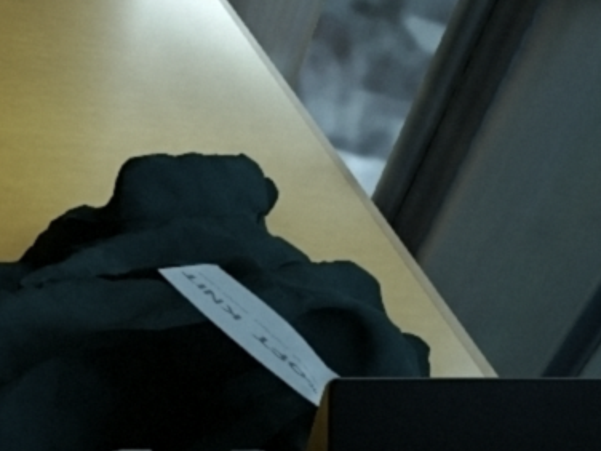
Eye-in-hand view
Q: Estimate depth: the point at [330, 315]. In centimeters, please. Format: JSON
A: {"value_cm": 18.9}
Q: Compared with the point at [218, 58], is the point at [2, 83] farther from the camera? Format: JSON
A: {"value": false}
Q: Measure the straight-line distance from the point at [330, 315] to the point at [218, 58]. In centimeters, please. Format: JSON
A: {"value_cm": 40.9}
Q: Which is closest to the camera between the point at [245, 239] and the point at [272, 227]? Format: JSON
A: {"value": "point at [245, 239]"}
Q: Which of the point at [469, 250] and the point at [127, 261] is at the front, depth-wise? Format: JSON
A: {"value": "point at [127, 261]"}
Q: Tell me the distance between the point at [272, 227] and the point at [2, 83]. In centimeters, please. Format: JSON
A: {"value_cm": 16.5}
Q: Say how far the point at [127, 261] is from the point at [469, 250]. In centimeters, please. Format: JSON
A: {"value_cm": 31.9}
